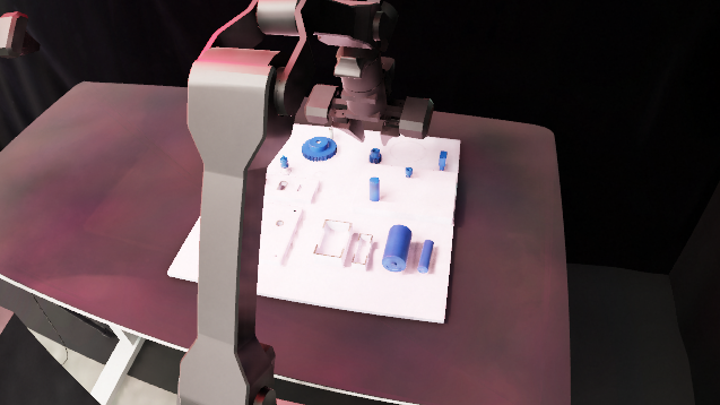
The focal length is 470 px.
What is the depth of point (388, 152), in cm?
81.9
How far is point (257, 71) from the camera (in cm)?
30.5
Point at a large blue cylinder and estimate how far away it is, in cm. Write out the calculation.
Pixel: (395, 244)
Endpoints: (392, 271), (401, 225)
Span in pixels = sqrt((401 - 392)^2 + (271 - 225)^2) = 47 px
Real span ≈ 6.4 cm
Distance from the camera = focal length * real span / span in pixels = 470 * 6.4 / 47 = 64.0 cm
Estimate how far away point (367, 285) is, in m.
0.600
